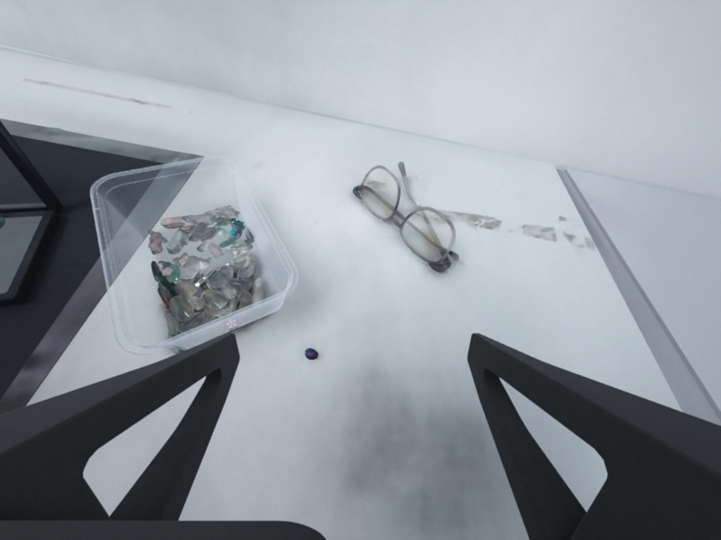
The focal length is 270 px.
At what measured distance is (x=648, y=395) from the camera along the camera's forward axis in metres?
0.245

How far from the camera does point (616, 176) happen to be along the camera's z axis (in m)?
0.468

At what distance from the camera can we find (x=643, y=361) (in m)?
0.265

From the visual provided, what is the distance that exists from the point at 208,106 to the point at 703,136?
2.418 feet

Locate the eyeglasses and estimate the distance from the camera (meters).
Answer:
(422, 222), 0.273 meters

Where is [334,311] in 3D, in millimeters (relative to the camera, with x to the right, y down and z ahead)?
(-24, 37, 241)

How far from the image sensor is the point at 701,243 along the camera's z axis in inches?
15.58

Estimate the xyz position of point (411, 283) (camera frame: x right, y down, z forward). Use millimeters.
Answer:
(52, 14, 271)

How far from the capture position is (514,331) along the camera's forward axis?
259mm

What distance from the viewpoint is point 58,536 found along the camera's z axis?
0.031 m

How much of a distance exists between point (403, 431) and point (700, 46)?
1.821 feet

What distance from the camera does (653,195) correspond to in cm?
45.1

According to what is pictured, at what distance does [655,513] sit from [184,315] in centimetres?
24.7

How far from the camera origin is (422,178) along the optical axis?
37.0 centimetres

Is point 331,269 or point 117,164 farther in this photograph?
point 117,164

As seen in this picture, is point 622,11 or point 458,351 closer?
point 458,351

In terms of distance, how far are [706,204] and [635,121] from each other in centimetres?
23.4
